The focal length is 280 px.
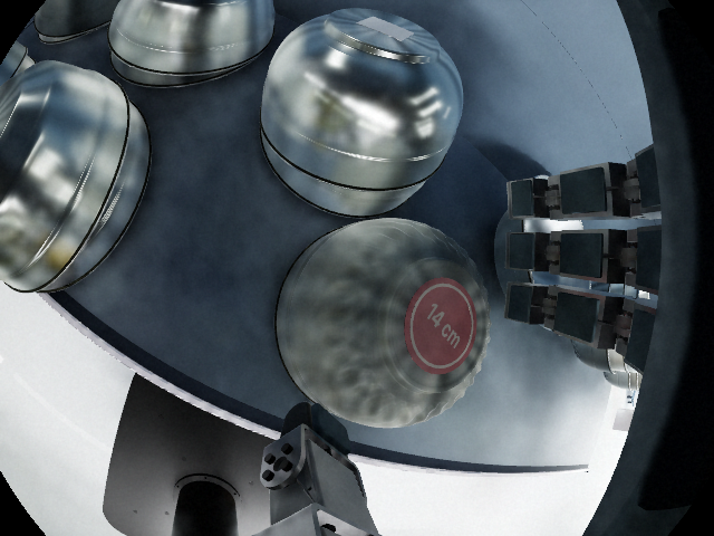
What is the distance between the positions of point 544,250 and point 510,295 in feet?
0.12

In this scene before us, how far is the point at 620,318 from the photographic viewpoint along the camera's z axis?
0.09 metres

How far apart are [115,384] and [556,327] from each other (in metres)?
1.24

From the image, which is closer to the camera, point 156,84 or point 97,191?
point 97,191

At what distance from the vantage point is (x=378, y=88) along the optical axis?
4.47 inches

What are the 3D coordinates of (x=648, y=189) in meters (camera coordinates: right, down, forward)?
(0.113, -0.030, 0.064)

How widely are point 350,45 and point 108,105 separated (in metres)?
0.14

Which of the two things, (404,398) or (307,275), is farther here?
(307,275)

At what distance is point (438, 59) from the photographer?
0.409ft

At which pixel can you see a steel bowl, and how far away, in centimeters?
[387,306], 12.1 centimeters

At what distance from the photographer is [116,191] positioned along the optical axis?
0.12 metres

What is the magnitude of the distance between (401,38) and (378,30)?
13mm

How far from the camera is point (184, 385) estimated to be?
14.0 centimetres

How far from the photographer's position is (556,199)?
0.14 metres

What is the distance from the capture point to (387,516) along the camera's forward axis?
107.3cm

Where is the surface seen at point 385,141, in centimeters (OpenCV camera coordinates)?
(1.4, -6.4, 13.2)

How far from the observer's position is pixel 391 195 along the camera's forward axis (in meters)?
0.18

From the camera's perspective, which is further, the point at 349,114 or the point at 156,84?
the point at 156,84
